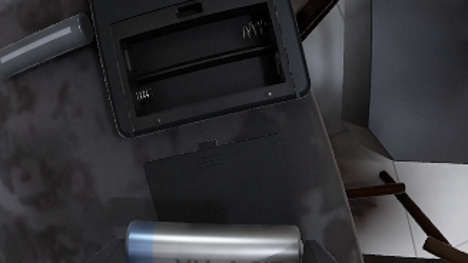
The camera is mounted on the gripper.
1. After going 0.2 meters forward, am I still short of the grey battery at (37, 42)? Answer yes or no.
No
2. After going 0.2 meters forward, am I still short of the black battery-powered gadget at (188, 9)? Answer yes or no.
No
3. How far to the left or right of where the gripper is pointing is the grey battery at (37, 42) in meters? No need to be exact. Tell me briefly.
Looks like 0.08 meters left.
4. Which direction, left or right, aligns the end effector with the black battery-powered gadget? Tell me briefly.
Left, I think.
